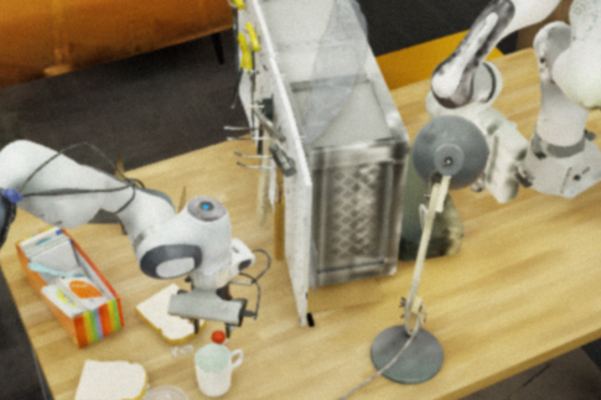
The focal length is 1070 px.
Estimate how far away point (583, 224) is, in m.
2.51
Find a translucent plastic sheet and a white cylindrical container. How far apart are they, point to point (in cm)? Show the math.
Translucent plastic sheet: pixel (335, 69), depth ≈ 224.4 cm
White cylindrical container: pixel (213, 369), depth ≈ 217.2 cm
Difference across the image ≈ 66.2 cm
Depth difference = 224.4 - 217.2 = 7.2 cm
Total distance = sqrt(difference across the image^2 + depth difference^2) = sqrt(66.2^2 + 7.2^2) = 66.6 cm
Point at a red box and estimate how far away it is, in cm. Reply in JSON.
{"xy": [102, 316], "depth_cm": 219.6}
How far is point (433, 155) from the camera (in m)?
1.98
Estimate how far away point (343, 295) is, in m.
2.33
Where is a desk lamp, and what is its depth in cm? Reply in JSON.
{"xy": [461, 155], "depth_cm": 191.3}
